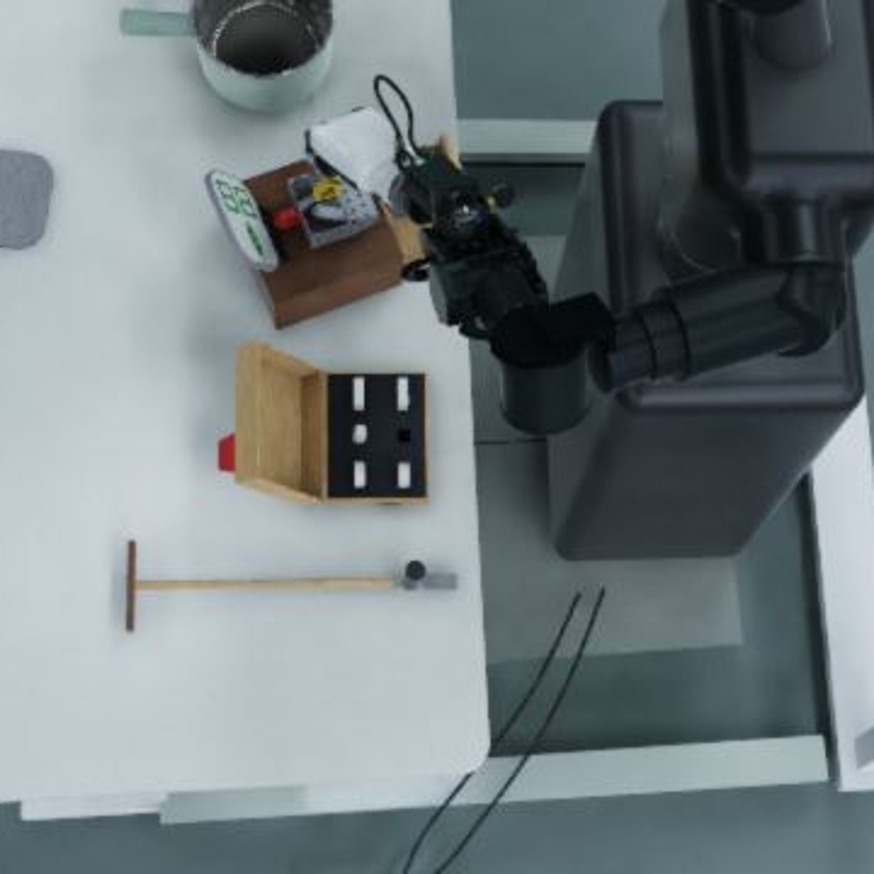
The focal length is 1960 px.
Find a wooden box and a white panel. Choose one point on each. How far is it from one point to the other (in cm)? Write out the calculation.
Wooden box: at (307, 430), depth ≈ 215.9 cm
White panel: at (258, 251), depth ≈ 208.3 cm
Gap in the image plane ≈ 19.5 cm
Depth gap = 215.9 − 208.3 = 7.6 cm
Distance = √(gap in the image plane² + depth gap²) = √(19.5² + 7.6²) = 20.9 cm
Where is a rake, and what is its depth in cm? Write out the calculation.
Location: (447, 581)
Edges: (126, 586), (458, 586)
Span in pixels = 458 − 126 = 332 px
Physical span ≈ 34.8 cm
Distance from the camera = focal length × physical span / span in pixels = 1960 × 34.8 / 332 = 205.4 cm
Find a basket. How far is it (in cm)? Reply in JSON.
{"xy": [362, 207], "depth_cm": 214.2}
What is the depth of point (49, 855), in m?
2.801
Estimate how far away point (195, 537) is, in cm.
211.4
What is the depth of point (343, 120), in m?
2.017
